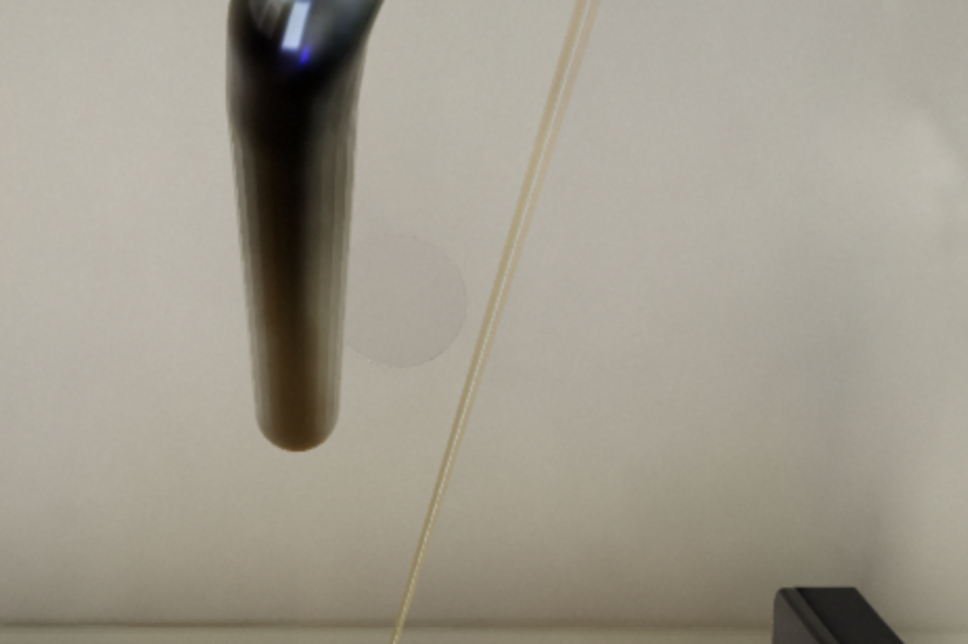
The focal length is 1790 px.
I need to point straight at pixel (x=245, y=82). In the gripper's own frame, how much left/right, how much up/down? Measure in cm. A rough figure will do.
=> 1 centimetre to the left, then 5 centimetres up
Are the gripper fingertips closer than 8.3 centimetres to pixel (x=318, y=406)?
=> No
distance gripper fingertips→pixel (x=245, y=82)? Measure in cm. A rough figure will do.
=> Approx. 9 centimetres
